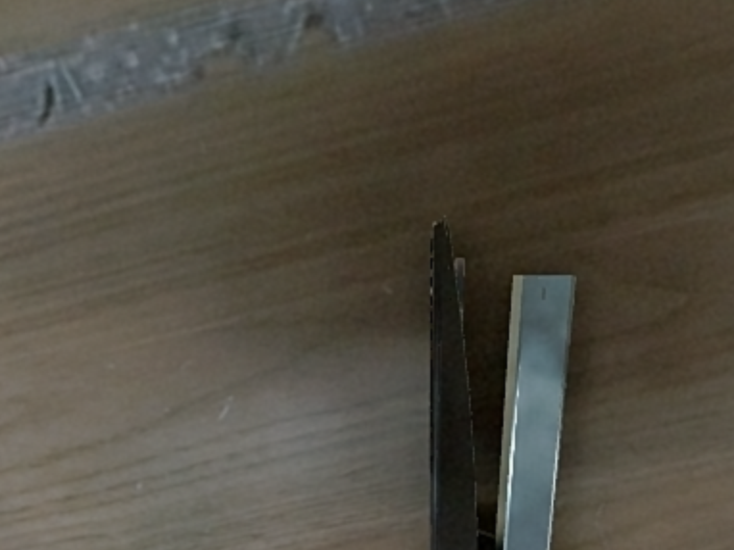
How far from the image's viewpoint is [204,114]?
16.9 centimetres

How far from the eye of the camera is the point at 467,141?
0.518 feet

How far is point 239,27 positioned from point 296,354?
9.4cm

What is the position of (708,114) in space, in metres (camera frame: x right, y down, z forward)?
(0.101, -0.044, 0.148)

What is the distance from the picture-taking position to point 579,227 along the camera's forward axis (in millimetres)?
152

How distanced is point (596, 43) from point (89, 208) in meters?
0.158

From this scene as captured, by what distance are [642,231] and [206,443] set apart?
0.512 ft

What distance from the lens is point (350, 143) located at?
0.534ft

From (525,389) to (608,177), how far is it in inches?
2.75

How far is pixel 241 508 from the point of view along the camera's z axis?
166 mm

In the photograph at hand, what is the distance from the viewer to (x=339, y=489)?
161 millimetres

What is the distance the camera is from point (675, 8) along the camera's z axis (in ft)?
0.493

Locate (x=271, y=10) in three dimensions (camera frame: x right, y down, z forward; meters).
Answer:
(-0.024, -0.069, 0.167)

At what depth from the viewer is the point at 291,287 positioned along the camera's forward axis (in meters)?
0.165

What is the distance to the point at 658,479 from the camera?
0.146m

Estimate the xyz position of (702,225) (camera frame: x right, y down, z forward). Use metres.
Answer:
(0.103, -0.013, 0.147)
